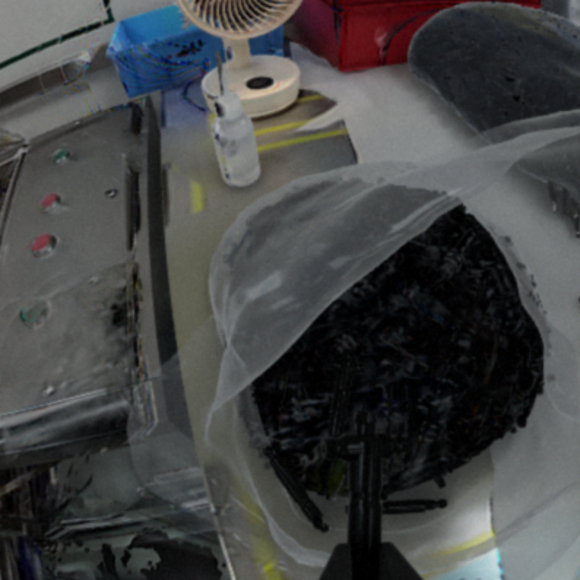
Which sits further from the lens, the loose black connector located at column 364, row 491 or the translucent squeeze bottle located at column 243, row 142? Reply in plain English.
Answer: In terms of distance to the camera, between the translucent squeeze bottle located at column 243, row 142 and the loose black connector located at column 364, row 491 the larger belongs to the translucent squeeze bottle.
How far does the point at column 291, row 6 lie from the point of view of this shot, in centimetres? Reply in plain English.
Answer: In camera coordinates, the point at column 291, row 6 has a depth of 32.4 centimetres.
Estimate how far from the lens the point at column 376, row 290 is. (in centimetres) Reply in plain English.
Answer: In camera coordinates, the point at column 376, row 290 has a depth of 22.2 centimetres.
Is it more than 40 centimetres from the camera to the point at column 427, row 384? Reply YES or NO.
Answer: NO
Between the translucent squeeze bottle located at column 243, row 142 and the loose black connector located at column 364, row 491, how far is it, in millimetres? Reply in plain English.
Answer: As the crow flies, the loose black connector located at column 364, row 491 to the translucent squeeze bottle located at column 243, row 142 is 295 millimetres.
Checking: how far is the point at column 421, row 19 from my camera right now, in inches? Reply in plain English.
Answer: The camera sees the point at column 421, row 19 at a depth of 16.6 inches.
